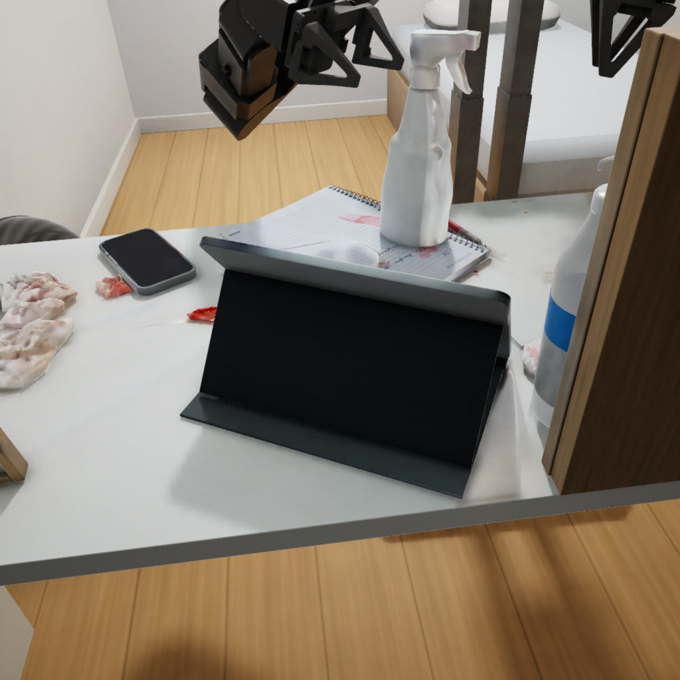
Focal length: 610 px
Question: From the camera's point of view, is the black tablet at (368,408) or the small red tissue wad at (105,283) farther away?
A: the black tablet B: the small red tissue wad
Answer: B

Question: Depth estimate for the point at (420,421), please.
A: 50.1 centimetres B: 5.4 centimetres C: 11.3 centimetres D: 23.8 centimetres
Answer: A

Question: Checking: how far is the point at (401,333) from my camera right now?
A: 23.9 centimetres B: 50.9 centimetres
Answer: B

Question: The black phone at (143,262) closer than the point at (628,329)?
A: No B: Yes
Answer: A

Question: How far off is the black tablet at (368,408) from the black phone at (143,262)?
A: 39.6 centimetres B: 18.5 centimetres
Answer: A

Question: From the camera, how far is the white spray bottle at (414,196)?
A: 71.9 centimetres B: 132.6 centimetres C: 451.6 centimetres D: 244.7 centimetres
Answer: A

